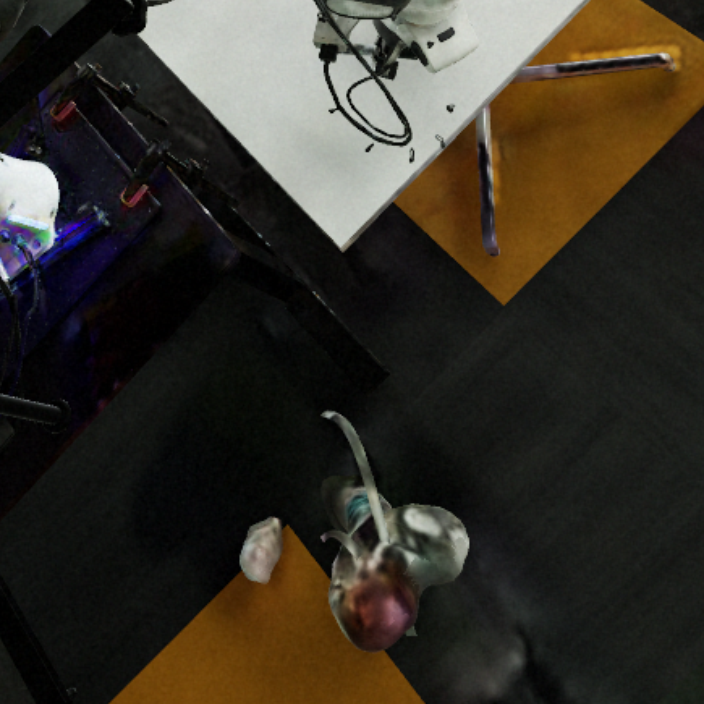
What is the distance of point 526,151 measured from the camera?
2099 millimetres

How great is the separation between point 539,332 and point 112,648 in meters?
1.107

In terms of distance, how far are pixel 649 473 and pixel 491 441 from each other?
0.908ft

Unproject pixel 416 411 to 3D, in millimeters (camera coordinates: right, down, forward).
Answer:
(119, 111, 2092)

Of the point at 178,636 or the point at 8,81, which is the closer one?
the point at 8,81

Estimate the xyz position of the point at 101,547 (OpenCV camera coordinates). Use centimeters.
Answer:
(-55.5, 42.7, 230.4)

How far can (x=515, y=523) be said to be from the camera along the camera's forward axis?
1989 mm

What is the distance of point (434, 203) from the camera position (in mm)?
2153

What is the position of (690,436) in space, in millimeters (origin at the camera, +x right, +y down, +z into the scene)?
(567, 134, 1907)

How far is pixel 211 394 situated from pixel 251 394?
99mm

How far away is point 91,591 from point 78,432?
3.127ft

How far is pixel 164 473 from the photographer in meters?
2.278

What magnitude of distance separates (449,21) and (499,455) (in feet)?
3.428

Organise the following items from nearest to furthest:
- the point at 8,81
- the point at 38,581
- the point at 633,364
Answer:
1. the point at 8,81
2. the point at 633,364
3. the point at 38,581

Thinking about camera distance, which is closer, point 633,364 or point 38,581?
point 633,364

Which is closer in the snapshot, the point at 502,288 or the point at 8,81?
the point at 8,81

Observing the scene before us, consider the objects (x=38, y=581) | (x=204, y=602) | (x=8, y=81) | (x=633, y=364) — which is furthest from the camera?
(x=38, y=581)

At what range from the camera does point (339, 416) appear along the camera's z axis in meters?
1.944

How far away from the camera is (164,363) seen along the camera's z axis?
2328 millimetres

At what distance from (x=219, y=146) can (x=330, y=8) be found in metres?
1.341

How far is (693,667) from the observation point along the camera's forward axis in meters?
1.849

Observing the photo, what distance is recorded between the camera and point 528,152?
2097 mm

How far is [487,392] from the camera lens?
204.7cm
